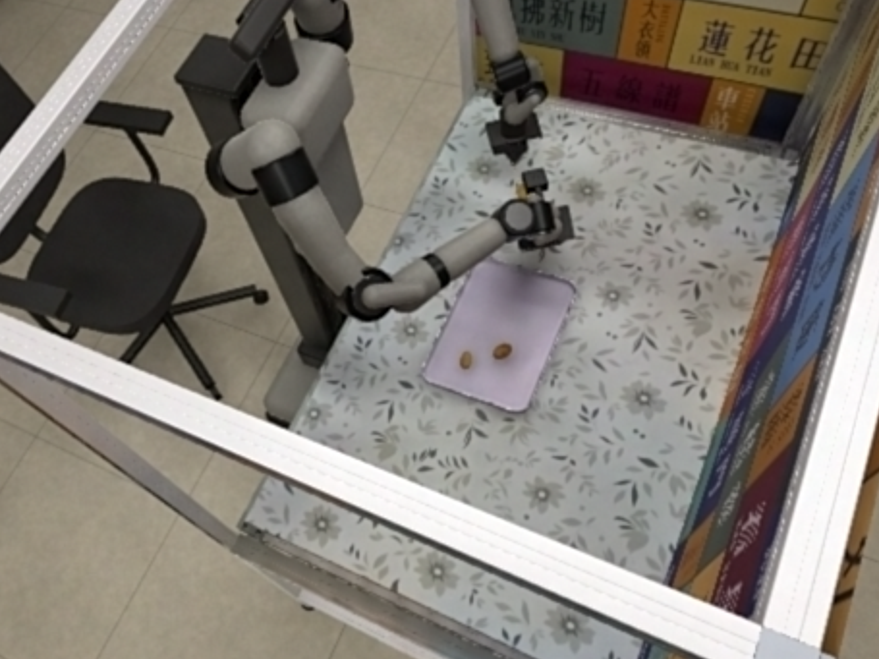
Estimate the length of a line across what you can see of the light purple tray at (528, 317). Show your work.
Real span ~ 21.9 cm
Opposite edges: (448, 311), (552, 354)
Apparent span = sqrt((552 - 448)**2 + (354 - 311)**2) = 113 px
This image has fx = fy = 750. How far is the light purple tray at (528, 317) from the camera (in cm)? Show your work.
Distance = focal length * real span / apparent span = 750 * 21.9 / 113 = 145.4 cm
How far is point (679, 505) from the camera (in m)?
1.268
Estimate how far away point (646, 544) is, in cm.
125.1
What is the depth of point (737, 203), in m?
1.497
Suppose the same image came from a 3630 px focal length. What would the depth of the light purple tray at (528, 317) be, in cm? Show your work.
Distance = focal length * real span / apparent span = 3630 * 21.9 / 113 = 703.5 cm
